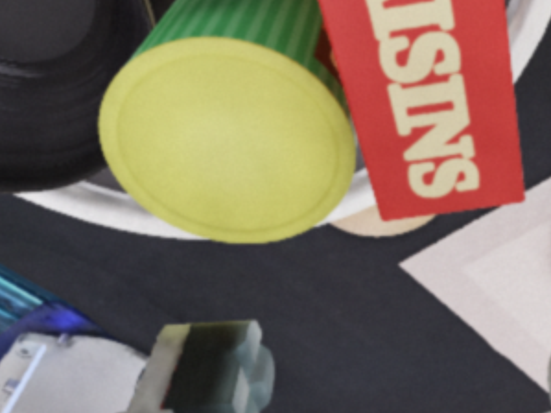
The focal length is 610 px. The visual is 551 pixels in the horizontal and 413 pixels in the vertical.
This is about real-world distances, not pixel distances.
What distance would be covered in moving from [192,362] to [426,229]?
0.451 meters

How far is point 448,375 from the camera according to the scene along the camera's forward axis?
673 mm

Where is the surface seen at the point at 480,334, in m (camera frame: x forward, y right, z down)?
(0.619, 0.216, 0.134)

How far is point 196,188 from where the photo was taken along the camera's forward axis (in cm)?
17.3

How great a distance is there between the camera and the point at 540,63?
1.332 feet

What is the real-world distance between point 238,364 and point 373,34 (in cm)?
6.2

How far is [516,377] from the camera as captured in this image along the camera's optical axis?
658 mm

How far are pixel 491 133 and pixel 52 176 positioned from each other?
0.191 meters

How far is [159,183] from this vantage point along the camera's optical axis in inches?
6.83

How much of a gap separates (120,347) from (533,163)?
1.516ft

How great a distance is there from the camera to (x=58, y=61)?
0.268 metres

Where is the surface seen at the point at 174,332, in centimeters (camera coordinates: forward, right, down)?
(11.4, -1.6, 2.1)

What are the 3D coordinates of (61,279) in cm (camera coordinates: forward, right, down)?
(65.0, -19.4, 6.6)

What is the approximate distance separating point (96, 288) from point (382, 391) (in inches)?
12.88

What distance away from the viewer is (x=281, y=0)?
0.527 ft

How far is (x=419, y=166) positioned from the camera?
12.8cm

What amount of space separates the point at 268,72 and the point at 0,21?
0.159 meters

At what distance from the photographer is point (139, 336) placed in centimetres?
68.9
